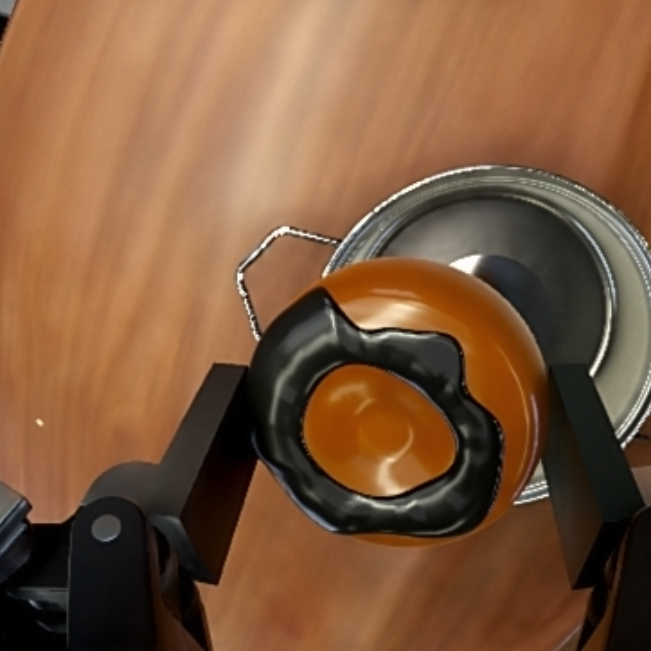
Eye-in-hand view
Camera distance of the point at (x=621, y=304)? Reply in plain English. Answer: 139 mm.
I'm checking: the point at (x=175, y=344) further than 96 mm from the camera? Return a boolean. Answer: true
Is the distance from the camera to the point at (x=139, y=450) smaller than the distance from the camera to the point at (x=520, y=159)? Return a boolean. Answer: false
